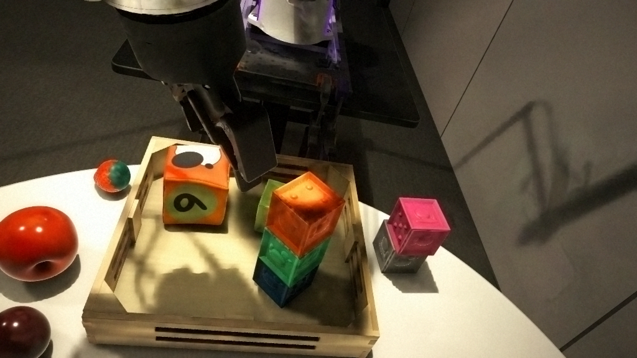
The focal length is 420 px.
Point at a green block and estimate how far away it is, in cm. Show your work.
Pixel: (278, 252)
Edge pixels: (258, 254), (320, 262)
Apparent size = √((320 - 258)² + (262 - 254)²) = 63 px
True size ≈ 7.4 cm
Distance = focal length · true size / apparent size = 420 · 7.4 / 63 = 49.3 cm
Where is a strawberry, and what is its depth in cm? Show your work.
Pixel: (104, 174)
Edge pixels: (104, 190), (122, 162)
Apparent size = √((122 - 104)² + (190 - 162)²) = 33 px
True size ≈ 4.4 cm
Distance = focal length · true size / apparent size = 420 · 4.4 / 33 = 56.0 cm
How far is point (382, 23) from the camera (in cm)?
119.5
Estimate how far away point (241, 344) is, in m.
0.449
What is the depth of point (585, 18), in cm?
135.3
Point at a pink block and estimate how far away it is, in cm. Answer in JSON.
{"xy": [427, 229], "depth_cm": 51.1}
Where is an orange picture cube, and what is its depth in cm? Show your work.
Pixel: (206, 201)
Edge pixels: (195, 223), (197, 145)
Apparent size = √((197 - 195)² + (223 - 145)²) = 78 px
True size ≈ 10.4 cm
Distance = focal length · true size / apparent size = 420 · 10.4 / 78 = 56.0 cm
